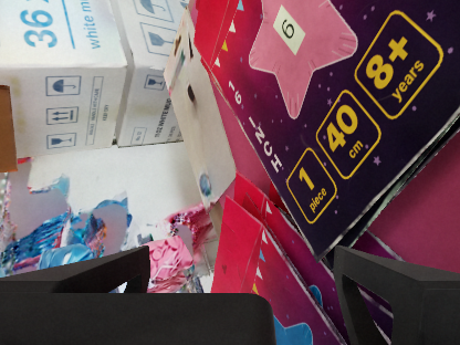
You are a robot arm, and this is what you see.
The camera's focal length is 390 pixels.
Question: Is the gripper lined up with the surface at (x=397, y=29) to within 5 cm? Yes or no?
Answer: no

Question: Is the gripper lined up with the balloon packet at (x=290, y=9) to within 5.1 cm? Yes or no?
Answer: no

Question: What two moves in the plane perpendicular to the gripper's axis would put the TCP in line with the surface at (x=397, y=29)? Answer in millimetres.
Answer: right by 69 and up by 98

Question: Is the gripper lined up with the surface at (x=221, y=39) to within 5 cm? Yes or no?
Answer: no

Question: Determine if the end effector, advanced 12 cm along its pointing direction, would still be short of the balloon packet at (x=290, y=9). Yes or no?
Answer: no

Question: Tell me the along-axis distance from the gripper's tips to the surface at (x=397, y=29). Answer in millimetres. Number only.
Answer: 27

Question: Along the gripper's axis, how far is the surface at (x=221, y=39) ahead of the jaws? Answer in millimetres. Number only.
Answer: 179

